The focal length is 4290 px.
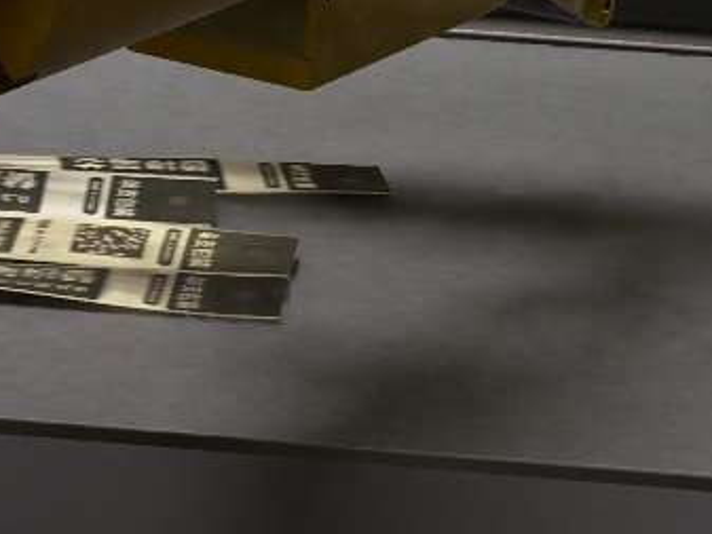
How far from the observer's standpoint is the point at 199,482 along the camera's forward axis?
2.799 feet

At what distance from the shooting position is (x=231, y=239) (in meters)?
0.975

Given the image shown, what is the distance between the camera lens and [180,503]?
85.2cm

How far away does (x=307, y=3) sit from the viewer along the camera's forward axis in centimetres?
79.3

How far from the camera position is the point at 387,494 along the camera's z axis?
0.851 m

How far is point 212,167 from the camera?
3.396 ft

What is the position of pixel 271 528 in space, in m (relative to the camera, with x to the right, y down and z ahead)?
(-0.017, 0.052, 0.850)

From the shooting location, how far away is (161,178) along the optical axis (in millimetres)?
1011

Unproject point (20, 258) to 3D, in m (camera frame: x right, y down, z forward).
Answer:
(-0.075, -0.002, 0.961)

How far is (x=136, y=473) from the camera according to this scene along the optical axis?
2.801 feet

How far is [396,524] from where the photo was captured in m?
0.850
